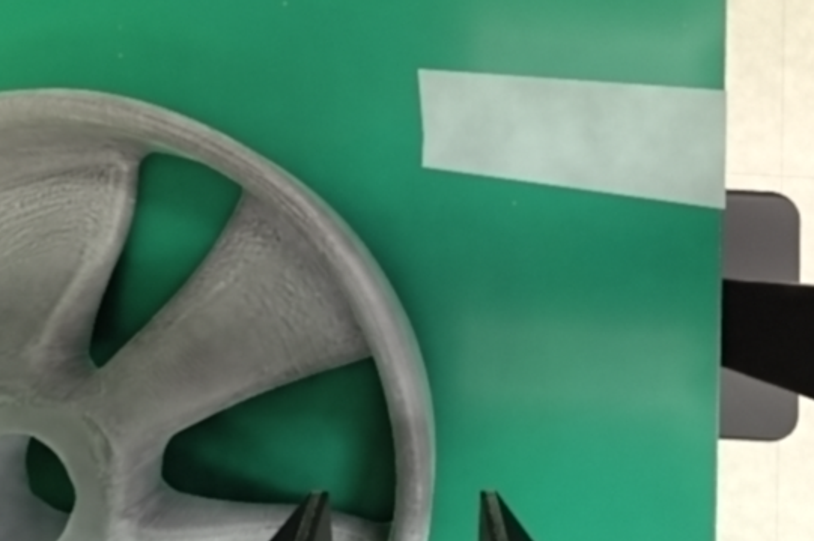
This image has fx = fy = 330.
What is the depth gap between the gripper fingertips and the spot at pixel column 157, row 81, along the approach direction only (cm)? 8.7
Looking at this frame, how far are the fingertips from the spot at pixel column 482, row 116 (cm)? 16.1
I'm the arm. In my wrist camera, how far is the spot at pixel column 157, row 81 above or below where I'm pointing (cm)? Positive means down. -15.1
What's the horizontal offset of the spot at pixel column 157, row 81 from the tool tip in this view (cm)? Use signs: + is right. -12.3
